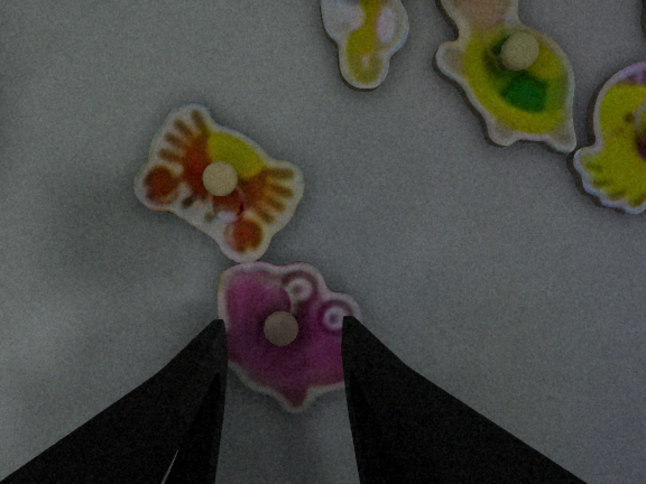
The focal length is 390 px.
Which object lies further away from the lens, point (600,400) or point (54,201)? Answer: point (600,400)
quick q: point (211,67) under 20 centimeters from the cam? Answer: yes
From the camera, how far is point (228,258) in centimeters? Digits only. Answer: 15
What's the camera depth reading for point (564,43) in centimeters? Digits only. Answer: 16
